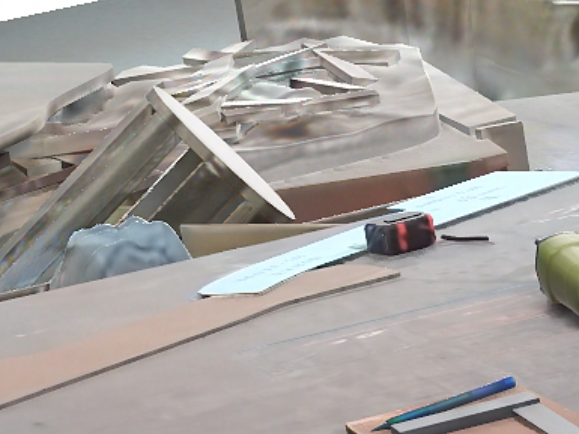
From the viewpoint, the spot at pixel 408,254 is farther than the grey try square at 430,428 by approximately 2.8 ft.
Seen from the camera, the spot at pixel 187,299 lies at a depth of 14.2 ft.
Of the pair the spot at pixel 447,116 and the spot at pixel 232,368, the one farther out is the spot at pixel 447,116.
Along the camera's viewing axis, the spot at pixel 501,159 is 16.5 ft out.
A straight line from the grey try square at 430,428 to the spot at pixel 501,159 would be 5.2 ft long.
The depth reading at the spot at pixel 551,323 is 12.8 ft.
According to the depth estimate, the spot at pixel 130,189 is 15.5 ft from the camera.
